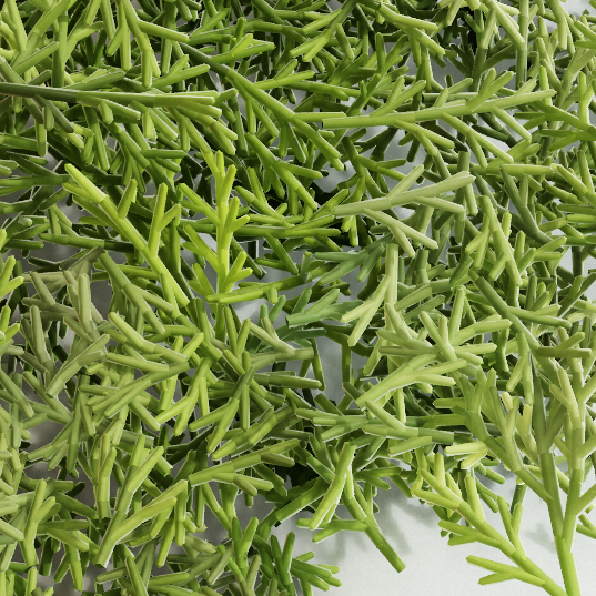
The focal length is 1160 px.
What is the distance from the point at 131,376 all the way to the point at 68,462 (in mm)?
20

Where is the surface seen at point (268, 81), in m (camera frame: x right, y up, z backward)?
(-0.006, 0.043, -0.234)

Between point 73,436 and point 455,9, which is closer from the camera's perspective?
point 73,436

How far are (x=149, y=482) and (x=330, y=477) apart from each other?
0.115ft

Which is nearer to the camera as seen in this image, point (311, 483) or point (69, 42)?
point (69, 42)

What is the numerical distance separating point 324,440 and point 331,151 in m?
0.057

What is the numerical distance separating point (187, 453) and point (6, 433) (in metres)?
0.036

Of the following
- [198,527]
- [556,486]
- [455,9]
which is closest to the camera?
[556,486]

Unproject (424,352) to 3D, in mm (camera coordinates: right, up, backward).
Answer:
(23, -10, -216)

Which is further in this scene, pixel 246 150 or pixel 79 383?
pixel 246 150

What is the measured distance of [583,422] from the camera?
207 millimetres

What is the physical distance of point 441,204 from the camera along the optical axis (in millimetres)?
221

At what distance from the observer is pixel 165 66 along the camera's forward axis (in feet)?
0.707

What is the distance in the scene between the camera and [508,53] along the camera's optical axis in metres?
0.264

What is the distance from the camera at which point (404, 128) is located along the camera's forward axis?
0.230 m

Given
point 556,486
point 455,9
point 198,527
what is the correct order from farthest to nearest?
point 455,9 > point 198,527 > point 556,486

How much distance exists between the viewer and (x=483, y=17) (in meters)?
0.268

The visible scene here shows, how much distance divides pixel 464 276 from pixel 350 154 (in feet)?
0.121

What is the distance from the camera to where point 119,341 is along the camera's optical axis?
0.224 m

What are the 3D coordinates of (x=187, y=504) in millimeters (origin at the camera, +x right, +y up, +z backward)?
(-22, -41, -232)

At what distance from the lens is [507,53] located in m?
0.264

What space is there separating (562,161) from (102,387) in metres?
0.107

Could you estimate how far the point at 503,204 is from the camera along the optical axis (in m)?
0.260
